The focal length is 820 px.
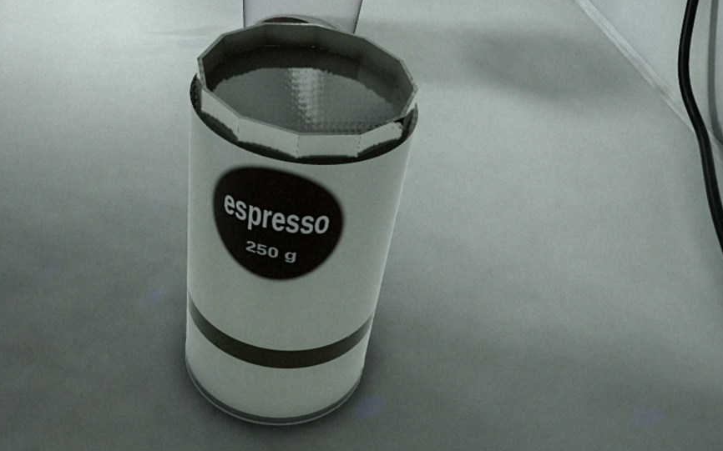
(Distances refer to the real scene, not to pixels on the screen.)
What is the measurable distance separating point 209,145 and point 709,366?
0.830 feet

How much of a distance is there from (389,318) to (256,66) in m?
0.140

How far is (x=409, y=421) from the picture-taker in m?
0.323

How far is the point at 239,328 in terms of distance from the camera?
28.1 cm

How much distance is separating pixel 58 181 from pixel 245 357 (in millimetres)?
171

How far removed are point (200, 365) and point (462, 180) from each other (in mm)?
200

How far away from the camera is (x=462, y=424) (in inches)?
12.81

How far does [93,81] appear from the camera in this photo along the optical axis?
0.474 metres

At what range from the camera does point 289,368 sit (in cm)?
29.1

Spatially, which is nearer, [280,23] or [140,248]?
[280,23]

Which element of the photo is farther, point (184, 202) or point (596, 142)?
point (596, 142)

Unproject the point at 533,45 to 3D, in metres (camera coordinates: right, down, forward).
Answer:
(0.124, -0.130, 0.592)

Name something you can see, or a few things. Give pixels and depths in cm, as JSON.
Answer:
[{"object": "cylindrical container", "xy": [326, 190], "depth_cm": 24.1}]

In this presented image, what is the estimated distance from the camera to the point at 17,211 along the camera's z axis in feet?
1.252

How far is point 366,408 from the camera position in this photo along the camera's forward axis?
325 millimetres

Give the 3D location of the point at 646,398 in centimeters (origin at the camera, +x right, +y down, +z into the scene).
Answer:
(12.1, 7.3, 35.0)

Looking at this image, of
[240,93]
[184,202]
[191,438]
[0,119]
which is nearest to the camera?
[240,93]

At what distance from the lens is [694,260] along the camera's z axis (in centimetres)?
42.7
